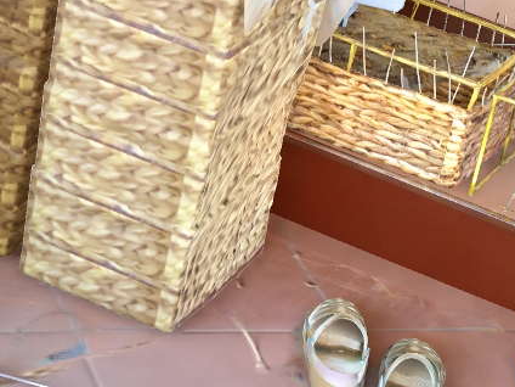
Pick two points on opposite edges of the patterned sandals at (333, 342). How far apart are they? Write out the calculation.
Physical size ≈ 8.9 cm
Edge pixels: (303, 342), (367, 342)
Apparent size = 367 − 303 = 64 px
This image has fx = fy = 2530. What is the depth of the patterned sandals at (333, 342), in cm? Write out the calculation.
Depth = focal length × physical size ÷ apparent size = 2530 × 8.9 ÷ 64 = 351.8 cm
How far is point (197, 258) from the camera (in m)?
3.50
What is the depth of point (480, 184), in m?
3.79
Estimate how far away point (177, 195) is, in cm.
341.4
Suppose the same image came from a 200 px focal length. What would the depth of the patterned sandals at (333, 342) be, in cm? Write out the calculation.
Depth = focal length × physical size ÷ apparent size = 200 × 8.9 ÷ 64 = 27.8 cm
